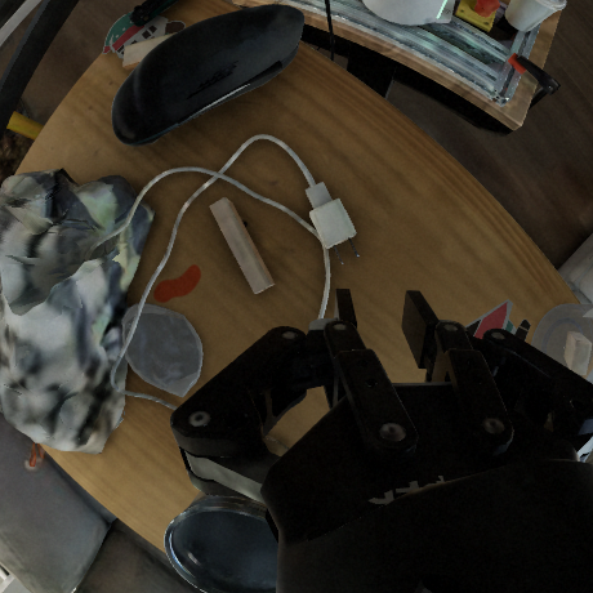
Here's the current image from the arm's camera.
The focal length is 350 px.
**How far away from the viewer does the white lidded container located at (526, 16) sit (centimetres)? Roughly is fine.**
38 cm

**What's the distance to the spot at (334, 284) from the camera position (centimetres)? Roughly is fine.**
27 cm

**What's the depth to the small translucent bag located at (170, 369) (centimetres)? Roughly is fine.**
27 cm

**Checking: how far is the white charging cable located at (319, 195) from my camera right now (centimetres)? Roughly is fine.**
25 cm

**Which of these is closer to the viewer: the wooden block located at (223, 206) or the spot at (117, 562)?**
The wooden block located at (223, 206)

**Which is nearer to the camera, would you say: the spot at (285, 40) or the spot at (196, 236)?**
The spot at (285, 40)

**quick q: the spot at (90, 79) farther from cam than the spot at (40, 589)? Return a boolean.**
False

